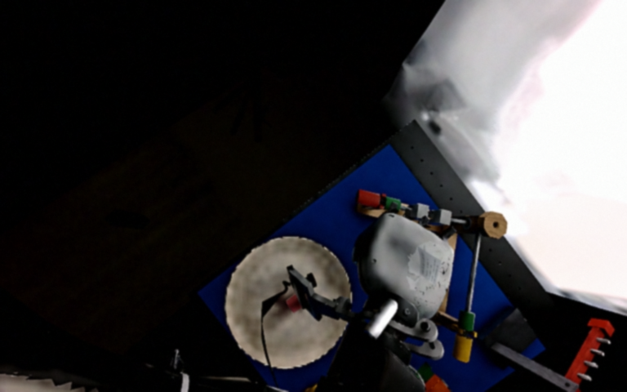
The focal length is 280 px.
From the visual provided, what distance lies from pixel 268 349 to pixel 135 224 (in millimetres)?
275

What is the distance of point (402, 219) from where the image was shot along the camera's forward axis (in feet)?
0.97

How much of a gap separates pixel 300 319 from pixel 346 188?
0.23m

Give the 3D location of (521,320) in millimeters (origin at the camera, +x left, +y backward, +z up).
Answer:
(-366, -497, -219)

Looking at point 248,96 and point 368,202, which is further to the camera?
point 248,96

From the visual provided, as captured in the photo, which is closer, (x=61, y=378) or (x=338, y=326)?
(x=61, y=378)

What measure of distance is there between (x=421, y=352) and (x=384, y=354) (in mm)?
61

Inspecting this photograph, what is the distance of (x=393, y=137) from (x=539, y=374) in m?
0.42

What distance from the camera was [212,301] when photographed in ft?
1.47

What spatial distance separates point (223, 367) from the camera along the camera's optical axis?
918mm

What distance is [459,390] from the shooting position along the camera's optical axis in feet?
1.61

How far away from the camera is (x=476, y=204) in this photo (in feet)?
1.74

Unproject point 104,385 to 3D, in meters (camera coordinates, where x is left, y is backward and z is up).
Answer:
(0.096, -0.130, -0.087)

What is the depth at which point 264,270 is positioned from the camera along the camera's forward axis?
0.46 m

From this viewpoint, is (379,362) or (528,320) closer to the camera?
(379,362)

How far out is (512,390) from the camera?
50.4 cm

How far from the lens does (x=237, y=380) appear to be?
0.570ft
